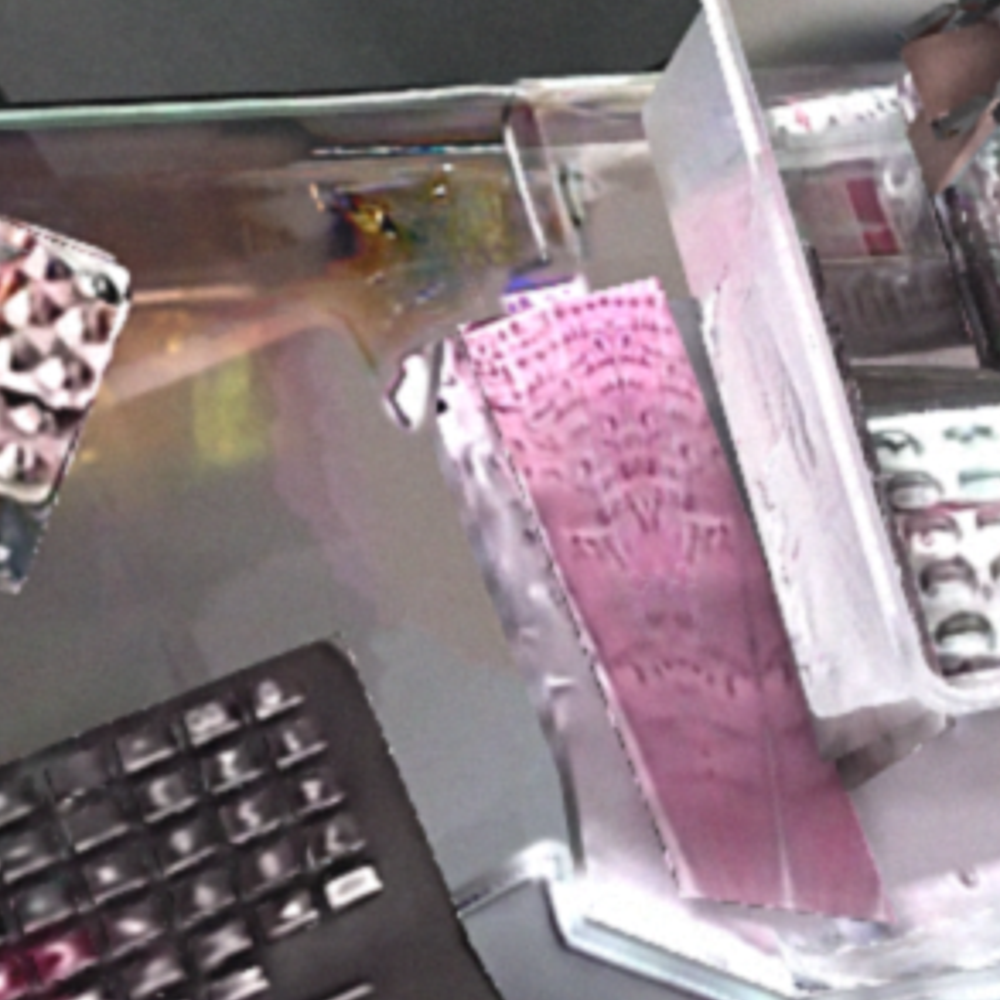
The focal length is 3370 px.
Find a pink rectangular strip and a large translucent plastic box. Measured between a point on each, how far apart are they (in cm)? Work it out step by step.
Pink rectangular strip: at (769, 837), depth ≈ 93.5 cm
Large translucent plastic box: at (807, 472), depth ≈ 93.3 cm
Difference in the image plane ≈ 10.2 cm
Depth difference = 93.5 - 93.3 = 0.2 cm
Distance = sqrt(difference in the image plane^2 + depth difference^2) = sqrt(10.2^2 + 0.2^2) = 10.2 cm
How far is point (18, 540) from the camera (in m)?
0.871
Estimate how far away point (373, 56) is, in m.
1.387
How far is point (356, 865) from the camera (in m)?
0.874
